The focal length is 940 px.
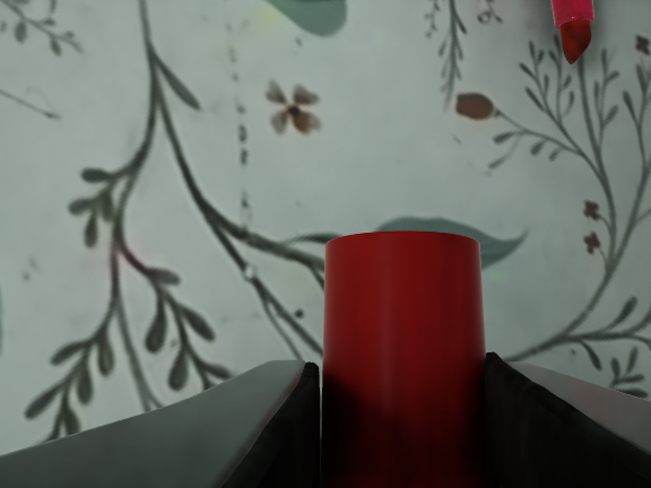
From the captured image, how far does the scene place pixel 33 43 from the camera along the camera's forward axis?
0.161 m

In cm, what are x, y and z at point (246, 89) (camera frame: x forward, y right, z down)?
(17.2, -1.4, -2.8)

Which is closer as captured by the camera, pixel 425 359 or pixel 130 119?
pixel 425 359

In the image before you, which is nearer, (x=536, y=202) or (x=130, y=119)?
(x=130, y=119)

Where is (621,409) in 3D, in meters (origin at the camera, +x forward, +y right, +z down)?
(0.061, 0.019, 0.011)

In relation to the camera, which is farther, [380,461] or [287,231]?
[287,231]

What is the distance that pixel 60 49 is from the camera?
0.162 meters

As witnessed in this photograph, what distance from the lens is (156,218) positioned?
16.4 cm

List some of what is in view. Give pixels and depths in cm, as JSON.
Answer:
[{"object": "red pen cap", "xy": [383, 438], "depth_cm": 8.4}]

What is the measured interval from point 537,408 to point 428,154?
12.1 centimetres

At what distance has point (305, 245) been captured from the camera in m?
0.172

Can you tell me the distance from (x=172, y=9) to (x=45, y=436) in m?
0.077

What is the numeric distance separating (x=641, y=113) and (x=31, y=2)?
12.5 cm

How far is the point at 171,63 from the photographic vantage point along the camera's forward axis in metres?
0.168

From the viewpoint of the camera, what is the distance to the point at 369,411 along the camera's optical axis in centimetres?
8.5

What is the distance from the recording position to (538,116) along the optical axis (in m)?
0.191

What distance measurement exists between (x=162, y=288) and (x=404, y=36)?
68 millimetres

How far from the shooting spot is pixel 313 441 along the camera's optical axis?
80 mm
